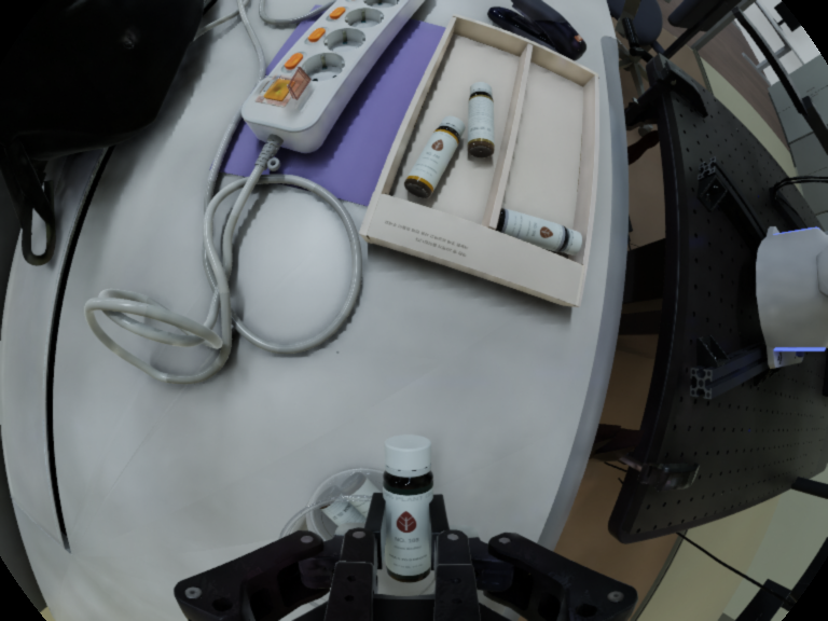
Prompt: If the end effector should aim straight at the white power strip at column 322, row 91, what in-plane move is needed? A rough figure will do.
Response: Left by 7 cm, up by 28 cm.

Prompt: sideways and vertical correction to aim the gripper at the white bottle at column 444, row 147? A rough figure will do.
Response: Right by 3 cm, up by 24 cm.

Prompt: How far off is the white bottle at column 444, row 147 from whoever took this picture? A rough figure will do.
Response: About 25 cm.

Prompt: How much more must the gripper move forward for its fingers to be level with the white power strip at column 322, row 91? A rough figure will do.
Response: About 6 cm.

